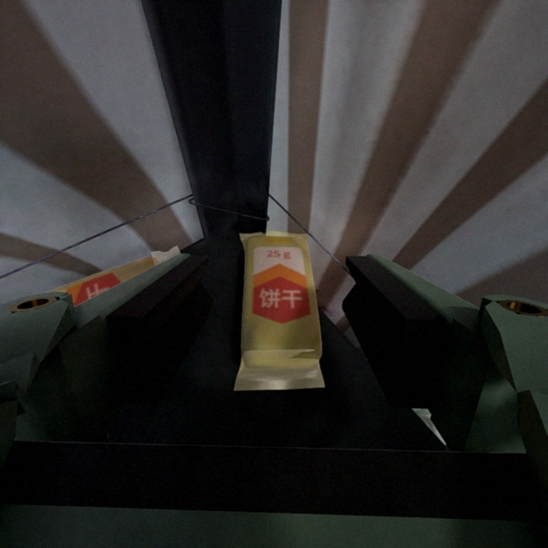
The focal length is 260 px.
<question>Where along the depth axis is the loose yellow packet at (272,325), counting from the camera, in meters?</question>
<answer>0.120</answer>
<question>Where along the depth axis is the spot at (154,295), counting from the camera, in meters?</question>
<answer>0.061</answer>
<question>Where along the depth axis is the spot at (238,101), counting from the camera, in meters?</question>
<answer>0.107</answer>
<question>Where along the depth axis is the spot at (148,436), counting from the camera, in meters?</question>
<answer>0.117</answer>
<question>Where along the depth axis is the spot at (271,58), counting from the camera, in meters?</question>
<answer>0.083</answer>
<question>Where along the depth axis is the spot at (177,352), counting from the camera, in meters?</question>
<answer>0.069</answer>
